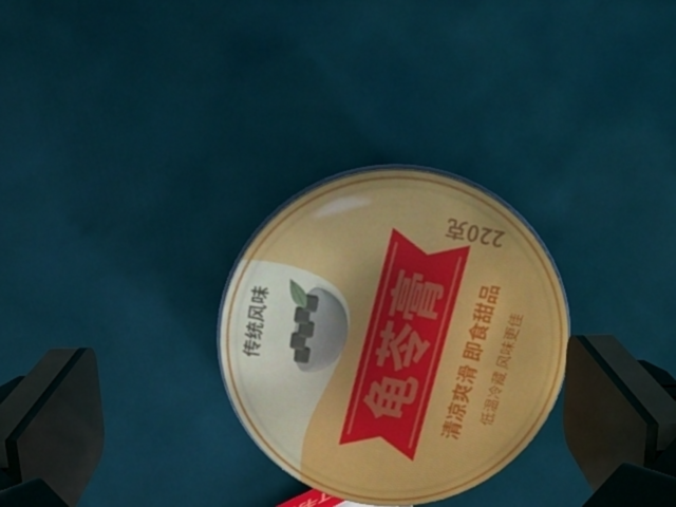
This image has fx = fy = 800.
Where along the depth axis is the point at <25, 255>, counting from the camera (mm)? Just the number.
221
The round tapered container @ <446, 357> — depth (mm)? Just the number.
175
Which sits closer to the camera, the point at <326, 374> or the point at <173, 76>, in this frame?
point at <326, 374>
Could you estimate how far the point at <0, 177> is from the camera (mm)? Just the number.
218
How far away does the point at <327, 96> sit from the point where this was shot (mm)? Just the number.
214
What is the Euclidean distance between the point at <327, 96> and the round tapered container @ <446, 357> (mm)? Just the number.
80
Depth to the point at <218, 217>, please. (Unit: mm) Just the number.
220
